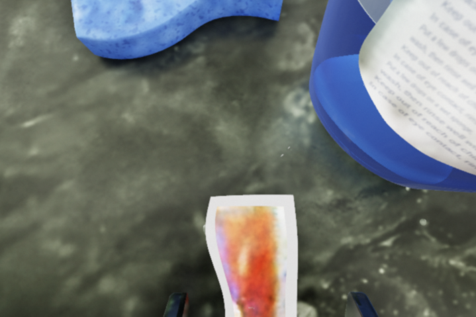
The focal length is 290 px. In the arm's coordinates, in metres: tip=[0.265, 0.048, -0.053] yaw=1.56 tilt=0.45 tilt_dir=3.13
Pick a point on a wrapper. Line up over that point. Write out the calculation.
Wrapper: at (260, 276)
Going straight down, the gripper lands at: (262, 290)
Gap right in the image ≈ -0.001 m
Gap up in the image ≈ 0.007 m
Image right, in the arm's axes = (cos(yaw), sin(yaw)) = (cos(1.56), sin(1.56)) = (0.011, 1.000)
Image up, in the arm's axes = (-sin(yaw), cos(yaw)) = (-1.000, 0.011)
Move = gap right · image right + gap up · image up = -0.001 · (0.011, 1.000) + 0.007 · (-1.000, 0.011) = (-0.007, -0.001) m
New position = tip + move = (0.265, 0.048) + (-0.007, -0.001) = (0.258, 0.047) m
Distance to move = √((-0.007)² + (-0.001)²) = 0.007 m
Lined up already (within 0.02 m)? 0.007 < 0.02, so yes
